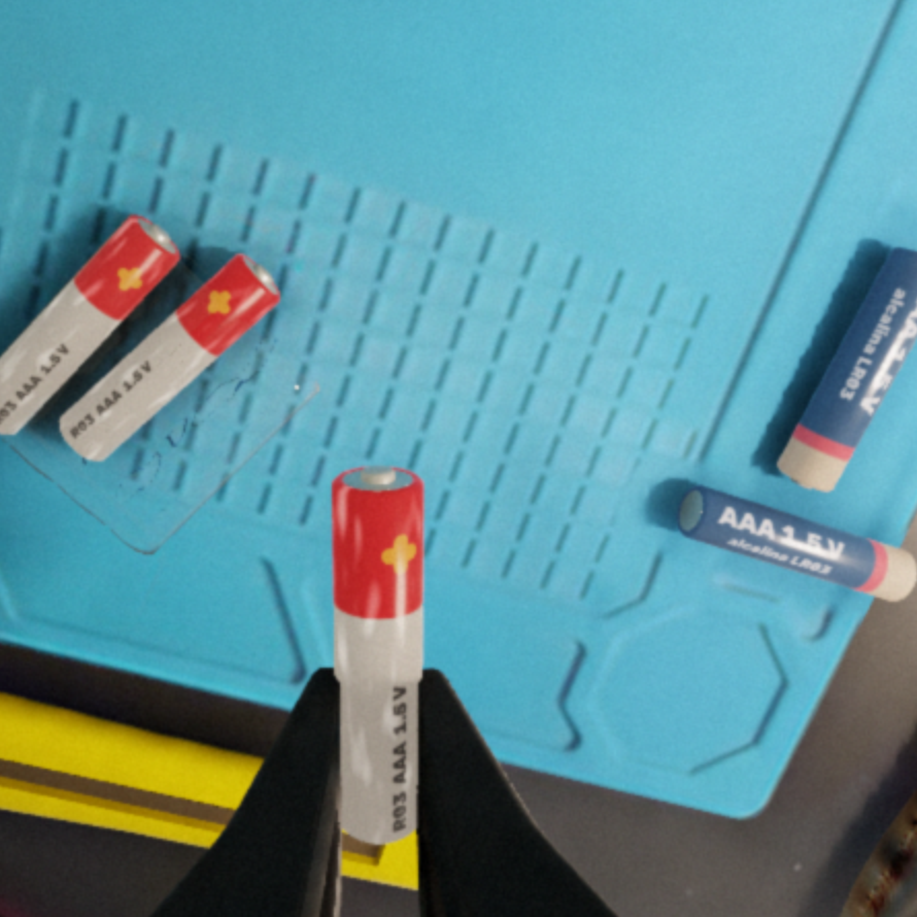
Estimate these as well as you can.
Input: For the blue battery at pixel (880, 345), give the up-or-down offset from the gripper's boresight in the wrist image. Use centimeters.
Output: Measured in the wrist cam image, the blue battery at pixel (880, 345)'s vertical distance from the end effector's aim line is 2.5 centimetres up.
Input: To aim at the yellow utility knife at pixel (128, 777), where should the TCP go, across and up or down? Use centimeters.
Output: Lining up the fingers on the yellow utility knife at pixel (128, 777) means moving them 4.6 centimetres to the left and 5.7 centimetres down.
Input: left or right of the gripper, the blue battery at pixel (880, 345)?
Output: To bring the tool in line with the blue battery at pixel (880, 345), nudge it right.
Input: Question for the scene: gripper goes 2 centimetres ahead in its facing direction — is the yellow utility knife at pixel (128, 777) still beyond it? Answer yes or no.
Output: yes
